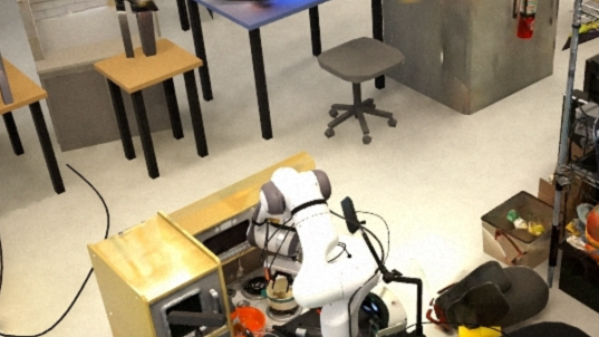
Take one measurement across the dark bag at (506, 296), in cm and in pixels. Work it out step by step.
True span ≈ 46.8 cm
Edge pixels: (442, 288), (547, 301)
Apparent span = √((547 - 442)² + (301 - 288)²) = 106 px
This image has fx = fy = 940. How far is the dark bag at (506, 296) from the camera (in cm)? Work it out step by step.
Depth = focal length · true span / apparent span = 940 · 46.8 / 106 = 415.0 cm
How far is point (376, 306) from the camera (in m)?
2.996
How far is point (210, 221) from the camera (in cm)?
322.4
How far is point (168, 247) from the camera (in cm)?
309.3
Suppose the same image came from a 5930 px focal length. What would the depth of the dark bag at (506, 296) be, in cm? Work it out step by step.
Depth = focal length · true span / apparent span = 5930 · 46.8 / 106 = 2618.2 cm
